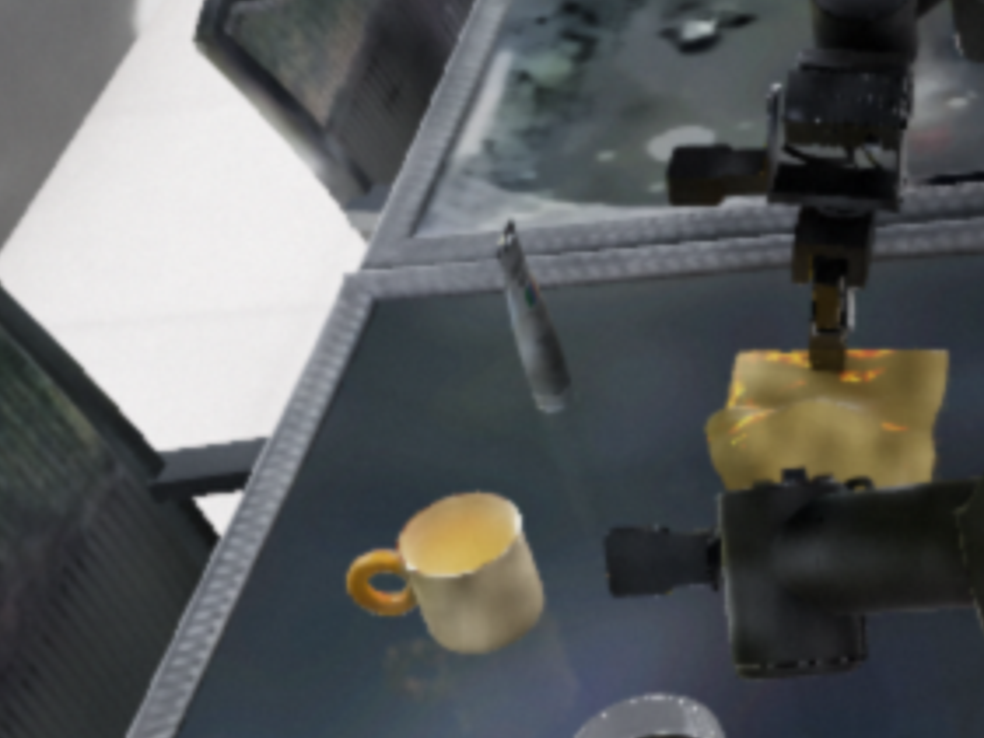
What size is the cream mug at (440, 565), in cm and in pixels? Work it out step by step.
Physical size ≈ 11.3 cm
Opposite edges: (416, 518), (484, 653)
Size in the image = √((484 − 416)² + (653 − 518)²) = 151 px
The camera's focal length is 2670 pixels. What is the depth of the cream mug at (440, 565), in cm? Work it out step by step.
Distance from the camera = focal length × physical size ÷ size in the image = 2670 × 11.3 ÷ 151 = 199.8 cm
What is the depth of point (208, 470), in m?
2.41
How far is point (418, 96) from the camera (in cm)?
290.7
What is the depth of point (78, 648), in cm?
234.9
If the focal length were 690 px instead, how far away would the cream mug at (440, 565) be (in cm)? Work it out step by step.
Distance from the camera = focal length × physical size ÷ size in the image = 690 × 11.3 ÷ 151 = 51.6 cm
